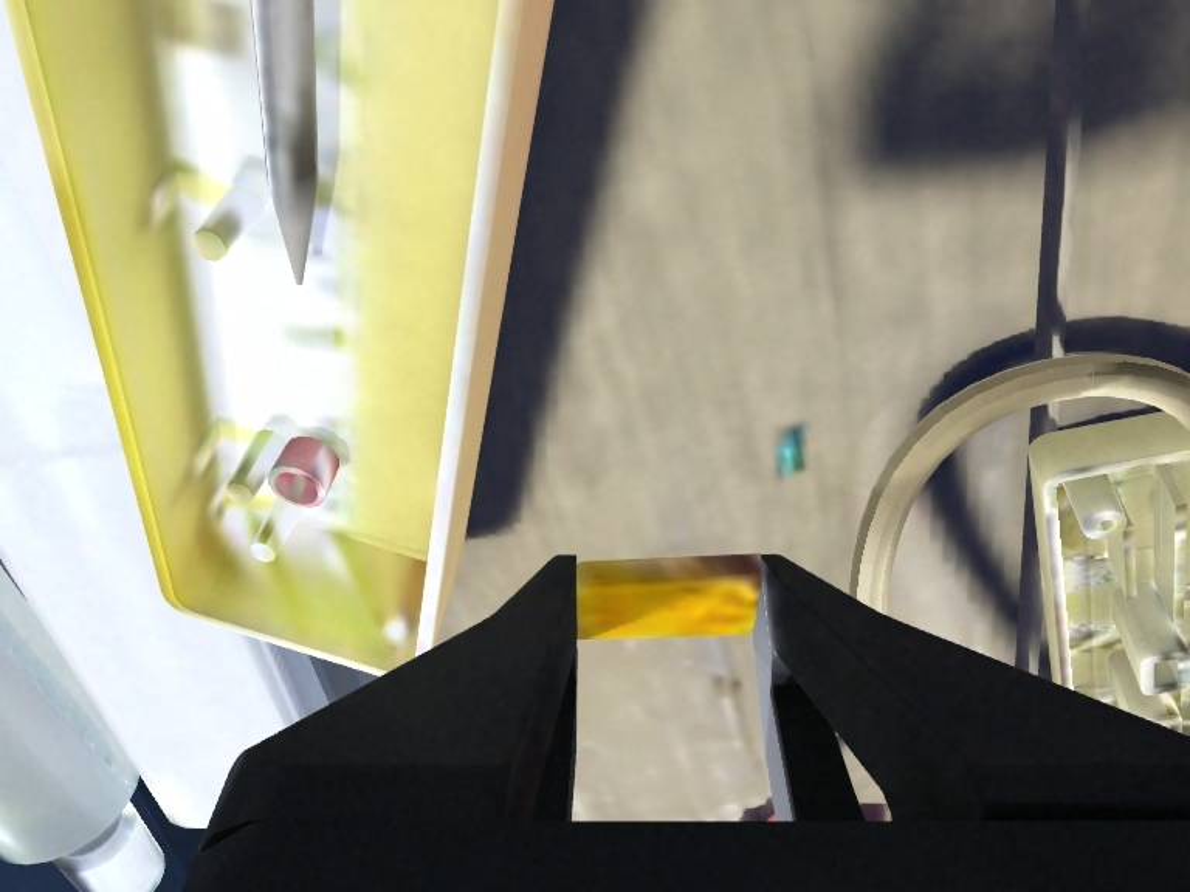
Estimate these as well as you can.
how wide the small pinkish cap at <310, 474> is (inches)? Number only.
0.4

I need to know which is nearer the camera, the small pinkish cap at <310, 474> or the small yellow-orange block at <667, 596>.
small yellow-orange block

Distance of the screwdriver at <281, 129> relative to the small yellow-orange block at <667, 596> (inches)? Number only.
3.2

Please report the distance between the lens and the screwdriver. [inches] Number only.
6.1

